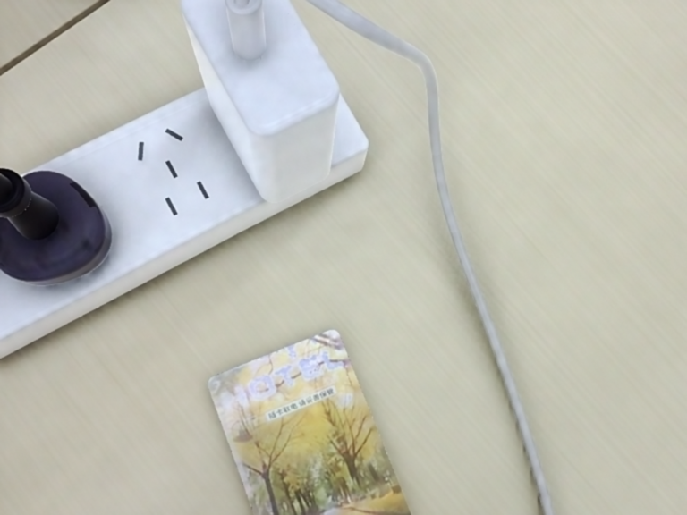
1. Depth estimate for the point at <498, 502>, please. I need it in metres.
0.258 metres
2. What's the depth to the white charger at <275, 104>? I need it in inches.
7.2 inches
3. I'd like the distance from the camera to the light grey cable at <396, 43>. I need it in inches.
6.3 inches
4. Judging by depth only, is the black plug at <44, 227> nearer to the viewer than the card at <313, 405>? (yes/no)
yes
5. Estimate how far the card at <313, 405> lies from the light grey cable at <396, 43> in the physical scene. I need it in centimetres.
14.7 centimetres
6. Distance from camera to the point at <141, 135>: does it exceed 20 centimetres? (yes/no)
yes
